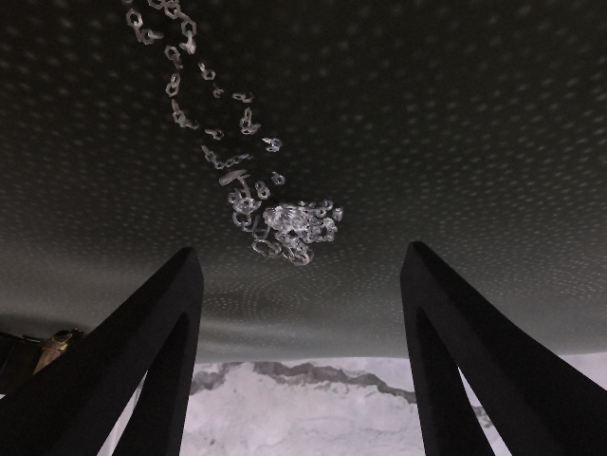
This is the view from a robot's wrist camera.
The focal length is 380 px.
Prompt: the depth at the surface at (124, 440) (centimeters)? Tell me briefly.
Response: Around 8 cm.

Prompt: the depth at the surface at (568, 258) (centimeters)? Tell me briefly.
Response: Around 12 cm.

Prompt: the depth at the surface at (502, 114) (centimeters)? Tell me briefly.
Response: Around 6 cm.

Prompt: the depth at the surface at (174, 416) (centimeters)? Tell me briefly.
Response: Around 8 cm.

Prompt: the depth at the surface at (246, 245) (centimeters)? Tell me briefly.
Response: Around 11 cm.

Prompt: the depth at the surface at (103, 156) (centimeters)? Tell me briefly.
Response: Around 7 cm.

